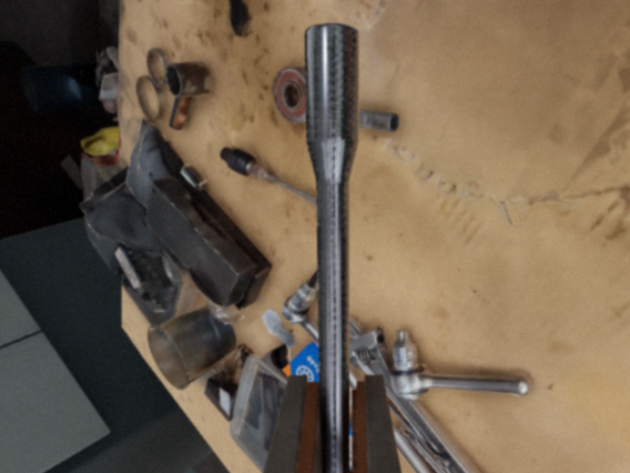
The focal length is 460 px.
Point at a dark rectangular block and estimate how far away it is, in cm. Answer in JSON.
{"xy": [239, 274], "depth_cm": 42.2}
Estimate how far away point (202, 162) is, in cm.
47.8
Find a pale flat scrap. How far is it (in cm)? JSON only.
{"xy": [280, 330], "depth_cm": 48.7}
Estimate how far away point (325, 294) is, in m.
0.101
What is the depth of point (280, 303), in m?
0.474
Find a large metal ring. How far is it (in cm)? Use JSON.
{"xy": [156, 89], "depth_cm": 47.5}
